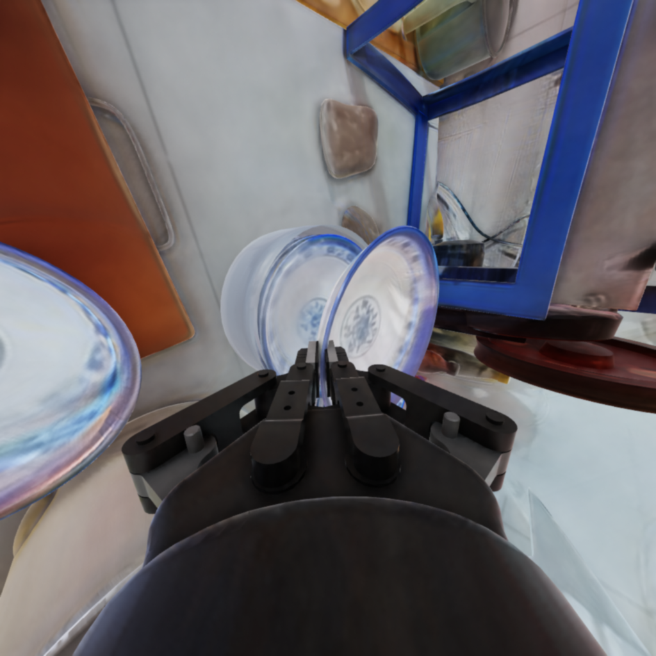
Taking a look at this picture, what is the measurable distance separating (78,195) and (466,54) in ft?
2.288

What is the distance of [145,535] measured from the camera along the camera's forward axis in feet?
0.400

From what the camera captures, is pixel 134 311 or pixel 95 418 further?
pixel 134 311

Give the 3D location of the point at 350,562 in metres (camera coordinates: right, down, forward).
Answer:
(0.002, 0.022, 0.022)

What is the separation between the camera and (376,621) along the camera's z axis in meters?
0.018

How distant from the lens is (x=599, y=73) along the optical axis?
0.594 feet

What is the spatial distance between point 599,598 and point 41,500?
46.0 cm

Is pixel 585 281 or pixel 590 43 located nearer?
pixel 590 43

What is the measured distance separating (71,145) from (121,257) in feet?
0.250

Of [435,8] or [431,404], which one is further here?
[435,8]

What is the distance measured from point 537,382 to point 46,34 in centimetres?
46.3

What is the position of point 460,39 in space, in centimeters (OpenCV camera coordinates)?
(25.1, -54.7, 43.2)

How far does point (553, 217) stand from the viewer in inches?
8.39

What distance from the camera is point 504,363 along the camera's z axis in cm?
25.5

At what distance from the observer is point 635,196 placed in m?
0.203

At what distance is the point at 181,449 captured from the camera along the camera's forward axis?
0.076 meters

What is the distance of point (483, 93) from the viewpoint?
0.408m
